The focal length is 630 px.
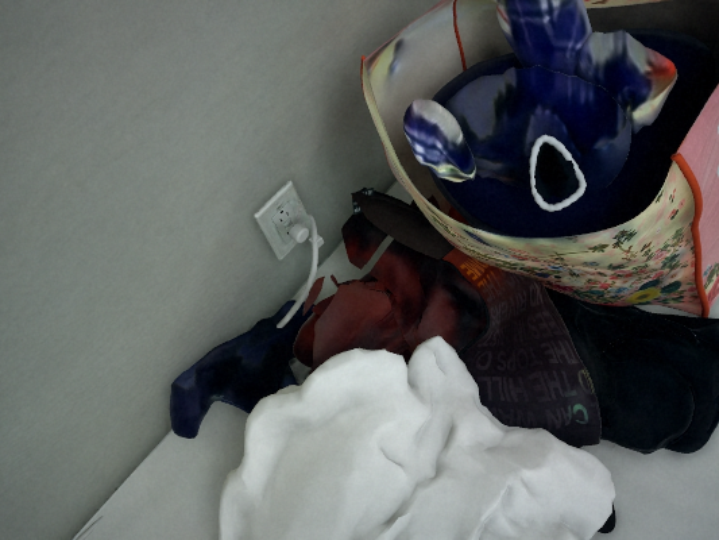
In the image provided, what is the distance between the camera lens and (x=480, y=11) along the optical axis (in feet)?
2.486

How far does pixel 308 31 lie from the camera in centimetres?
70.2

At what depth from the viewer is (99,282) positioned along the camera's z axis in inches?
26.06

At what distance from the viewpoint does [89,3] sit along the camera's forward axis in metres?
0.496

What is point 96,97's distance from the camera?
1.786 ft

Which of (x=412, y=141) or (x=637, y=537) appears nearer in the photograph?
(x=412, y=141)

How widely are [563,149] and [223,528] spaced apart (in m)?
0.571

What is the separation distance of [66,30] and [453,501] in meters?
0.540

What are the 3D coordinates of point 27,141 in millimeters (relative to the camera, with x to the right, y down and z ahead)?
(-272, -106, 517)

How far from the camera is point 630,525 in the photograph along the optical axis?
751 mm

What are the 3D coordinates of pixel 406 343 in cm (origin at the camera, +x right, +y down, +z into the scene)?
(5.9, 9.1, 78.1)

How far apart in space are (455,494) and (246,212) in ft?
1.358

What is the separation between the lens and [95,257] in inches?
25.15

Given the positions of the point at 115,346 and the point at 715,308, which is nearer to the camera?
the point at 115,346

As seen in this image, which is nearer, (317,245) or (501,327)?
(501,327)

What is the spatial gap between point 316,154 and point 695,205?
460 mm

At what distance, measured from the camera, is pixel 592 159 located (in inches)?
25.12
